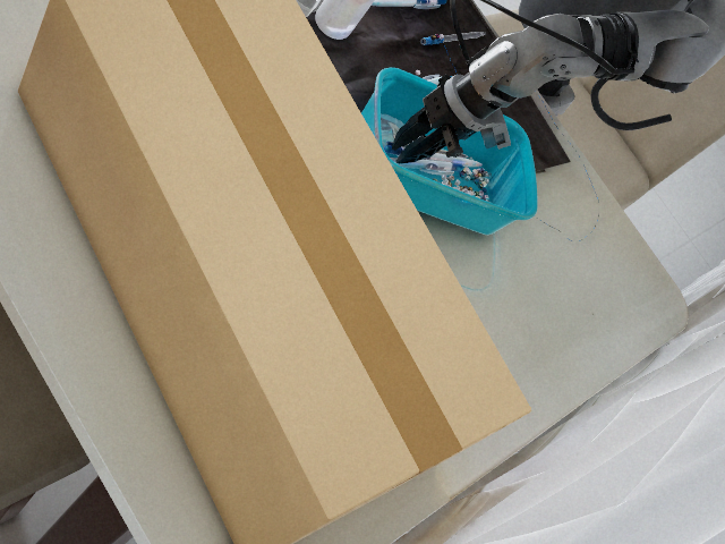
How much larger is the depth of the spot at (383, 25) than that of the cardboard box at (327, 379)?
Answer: 482 mm.
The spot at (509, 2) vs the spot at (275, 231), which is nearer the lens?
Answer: The spot at (275, 231).
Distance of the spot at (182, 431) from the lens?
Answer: 762 mm.
